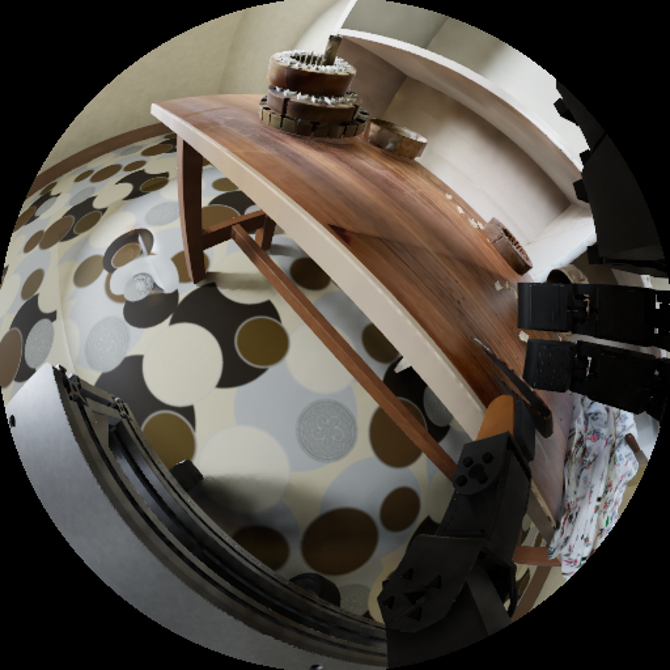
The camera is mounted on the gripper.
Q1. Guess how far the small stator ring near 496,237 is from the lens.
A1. The small stator ring near 496,237 sits about 23.3 centimetres away.

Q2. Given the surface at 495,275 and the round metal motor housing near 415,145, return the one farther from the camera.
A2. The round metal motor housing near 415,145 is farther.

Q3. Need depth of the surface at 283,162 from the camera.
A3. Roughly 13.9 centimetres.

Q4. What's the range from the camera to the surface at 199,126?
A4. Roughly 13.9 centimetres.

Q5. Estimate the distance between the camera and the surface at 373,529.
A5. Somewhere near 43.4 centimetres.

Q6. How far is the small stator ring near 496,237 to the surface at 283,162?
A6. About 26.5 centimetres apart.

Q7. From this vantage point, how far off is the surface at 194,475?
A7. The depth is 27.5 centimetres.

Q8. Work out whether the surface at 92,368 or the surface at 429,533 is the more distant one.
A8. The surface at 429,533, I'd say.

